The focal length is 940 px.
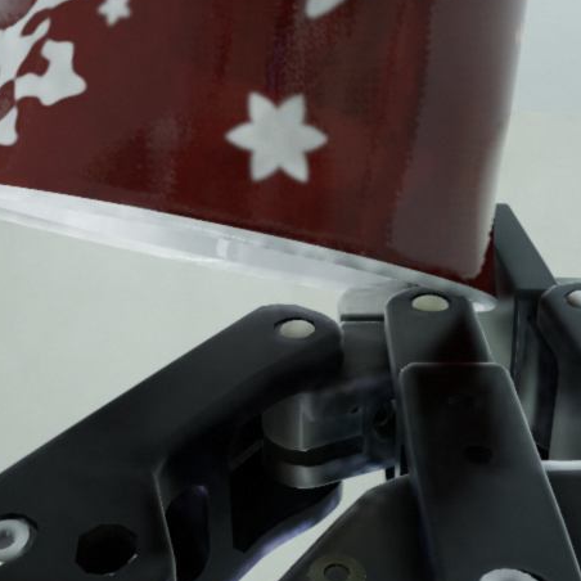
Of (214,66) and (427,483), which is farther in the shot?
(214,66)

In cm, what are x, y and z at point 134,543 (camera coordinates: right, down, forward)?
(-1.4, 2.3, 8.7)

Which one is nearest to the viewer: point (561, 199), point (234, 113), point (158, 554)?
point (158, 554)

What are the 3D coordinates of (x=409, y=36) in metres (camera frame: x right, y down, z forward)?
(0.015, -0.032, 0.119)

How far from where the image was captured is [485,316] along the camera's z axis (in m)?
0.16

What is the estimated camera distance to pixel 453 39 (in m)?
0.12

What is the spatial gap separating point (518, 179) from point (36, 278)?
8.63 inches

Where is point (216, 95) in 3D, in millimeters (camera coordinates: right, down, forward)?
(-9, -23, 112)

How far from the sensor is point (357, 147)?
0.381ft

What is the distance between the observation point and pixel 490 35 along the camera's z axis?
0.426 ft

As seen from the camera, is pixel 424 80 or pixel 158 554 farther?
pixel 424 80

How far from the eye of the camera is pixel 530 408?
0.442ft

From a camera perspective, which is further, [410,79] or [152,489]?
[410,79]

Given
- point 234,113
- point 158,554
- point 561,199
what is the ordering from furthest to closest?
point 561,199, point 234,113, point 158,554

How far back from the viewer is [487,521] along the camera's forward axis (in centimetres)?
8.2

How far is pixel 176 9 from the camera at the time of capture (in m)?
0.11

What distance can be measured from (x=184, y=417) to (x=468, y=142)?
0.183ft

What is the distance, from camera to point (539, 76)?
356 mm

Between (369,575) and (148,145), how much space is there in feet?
0.18

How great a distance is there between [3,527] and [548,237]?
34.5 cm

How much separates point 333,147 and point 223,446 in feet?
0.12

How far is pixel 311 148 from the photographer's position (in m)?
0.11

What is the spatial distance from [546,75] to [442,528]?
0.992ft
